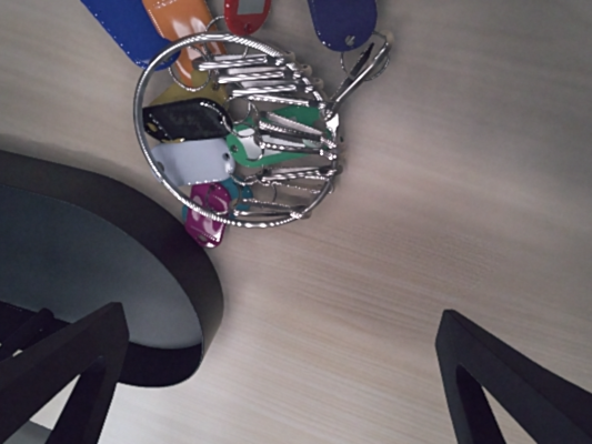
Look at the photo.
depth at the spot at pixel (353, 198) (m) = 0.18
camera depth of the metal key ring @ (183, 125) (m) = 0.17
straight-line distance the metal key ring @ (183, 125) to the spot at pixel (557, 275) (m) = 0.17
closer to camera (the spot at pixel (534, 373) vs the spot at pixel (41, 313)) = spot at pixel (534, 373)
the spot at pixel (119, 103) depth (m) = 0.19
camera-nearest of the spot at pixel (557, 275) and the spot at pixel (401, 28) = spot at pixel (401, 28)
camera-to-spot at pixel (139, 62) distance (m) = 0.15
